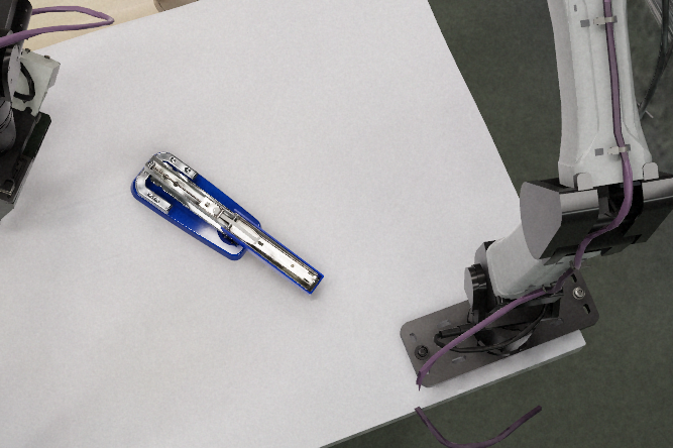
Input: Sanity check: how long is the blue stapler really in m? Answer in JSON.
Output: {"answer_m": 0.21}
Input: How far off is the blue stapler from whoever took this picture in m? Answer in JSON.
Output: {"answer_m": 1.63}
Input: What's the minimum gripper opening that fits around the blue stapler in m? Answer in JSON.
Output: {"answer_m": 0.05}
